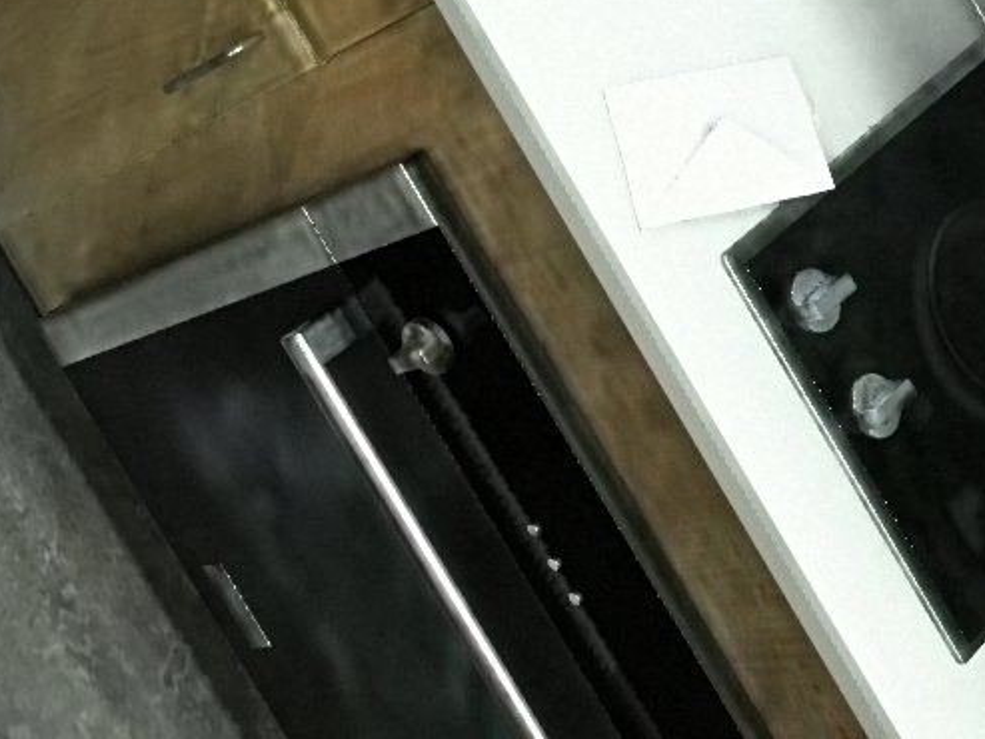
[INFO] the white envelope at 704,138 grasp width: 9 centimetres
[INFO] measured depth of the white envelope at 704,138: 131 centimetres
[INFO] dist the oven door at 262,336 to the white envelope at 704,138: 42 centimetres
